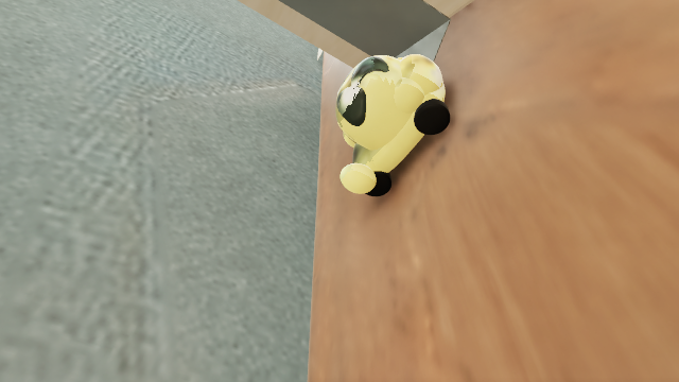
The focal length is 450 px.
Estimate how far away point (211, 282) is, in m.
0.147
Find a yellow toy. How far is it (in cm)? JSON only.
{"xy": [398, 89], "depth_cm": 10.8}
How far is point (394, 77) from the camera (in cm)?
10.8
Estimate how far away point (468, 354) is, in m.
0.072
